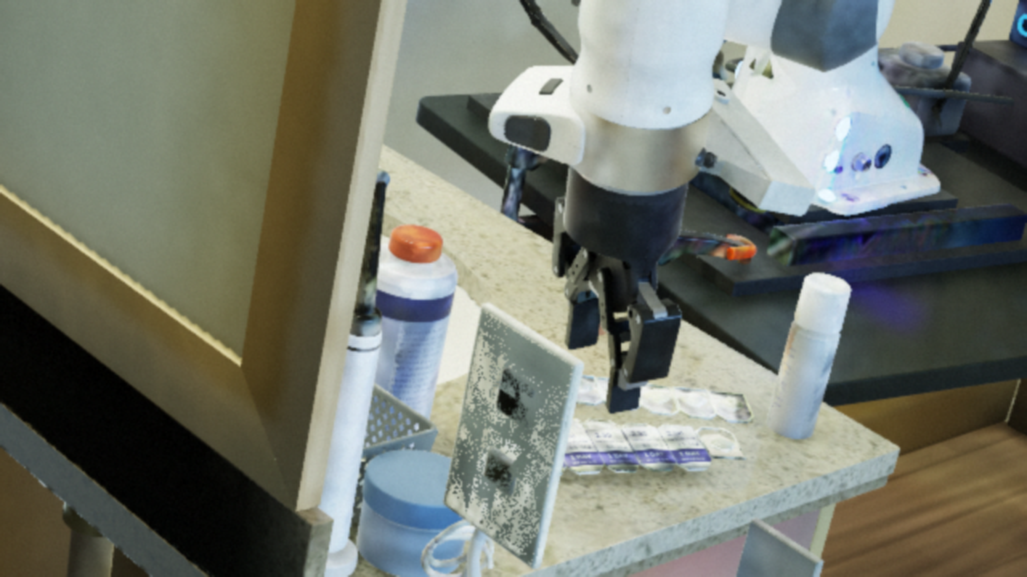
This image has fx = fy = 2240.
- How wide does the bottle at (x=783, y=420) measure (m)?
- Approx. 0.03 m
- What depth does the camera see the bottle at (x=783, y=420) at (m)?
- Approx. 1.62 m
